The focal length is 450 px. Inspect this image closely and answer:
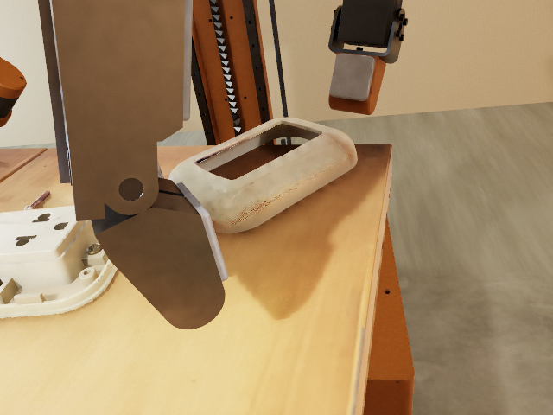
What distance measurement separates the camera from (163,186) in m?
0.118

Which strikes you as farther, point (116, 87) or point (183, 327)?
point (183, 327)

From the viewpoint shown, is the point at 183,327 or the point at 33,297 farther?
the point at 33,297

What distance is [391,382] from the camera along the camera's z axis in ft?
1.963

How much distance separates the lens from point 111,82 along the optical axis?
85mm

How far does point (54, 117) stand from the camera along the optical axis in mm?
118

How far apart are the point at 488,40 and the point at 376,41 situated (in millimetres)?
1935

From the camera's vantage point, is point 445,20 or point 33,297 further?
point 445,20

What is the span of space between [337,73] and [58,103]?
0.564 feet

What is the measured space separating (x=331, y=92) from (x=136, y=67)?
0.185m

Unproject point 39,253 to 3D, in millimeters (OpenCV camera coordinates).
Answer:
(-94, 18, 179)

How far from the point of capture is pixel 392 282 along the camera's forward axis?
2.443 feet

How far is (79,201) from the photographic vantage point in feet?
0.295

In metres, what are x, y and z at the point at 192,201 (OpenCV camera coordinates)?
(-0.021, -0.001, 0.113)

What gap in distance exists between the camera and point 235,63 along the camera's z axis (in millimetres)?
871

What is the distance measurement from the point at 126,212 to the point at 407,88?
210.2cm

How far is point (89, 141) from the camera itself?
0.285ft

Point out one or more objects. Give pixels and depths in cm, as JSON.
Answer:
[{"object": "white outlet cover plate", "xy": [308, 175], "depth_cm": 22.3}]
